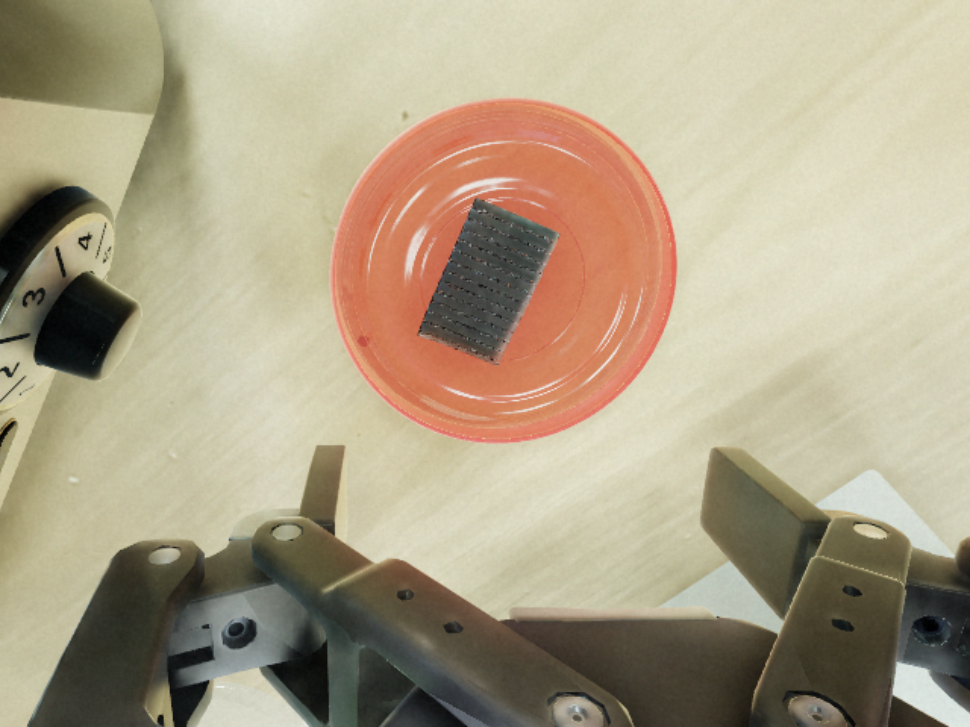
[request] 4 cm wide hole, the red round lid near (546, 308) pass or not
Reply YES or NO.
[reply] NO
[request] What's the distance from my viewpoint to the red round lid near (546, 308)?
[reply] It's about 18.0 cm away.
